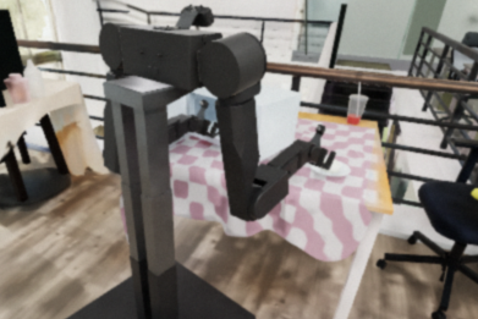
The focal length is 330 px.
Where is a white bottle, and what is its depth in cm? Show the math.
Location: (34, 76)
Edges: (29, 60), (38, 97)
Apparent span = √((38 - 29)² + (97 - 60)²) = 38 px
Physical span ≈ 22.2 cm
Depth = focal length · physical span / apparent span = 330 · 22.2 / 38 = 192.8 cm
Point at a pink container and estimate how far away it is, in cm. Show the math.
Location: (21, 83)
Edges: (15, 73), (19, 103)
Apparent span = √((19 - 15)² + (103 - 73)²) = 30 px
Physical span ≈ 16.8 cm
Depth = focal length · physical span / apparent span = 330 · 16.8 / 30 = 184.8 cm
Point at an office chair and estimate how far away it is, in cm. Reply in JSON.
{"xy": [462, 223], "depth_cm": 147.3}
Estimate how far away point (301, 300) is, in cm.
172.4
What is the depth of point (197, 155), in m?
1.428
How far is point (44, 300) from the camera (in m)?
1.675
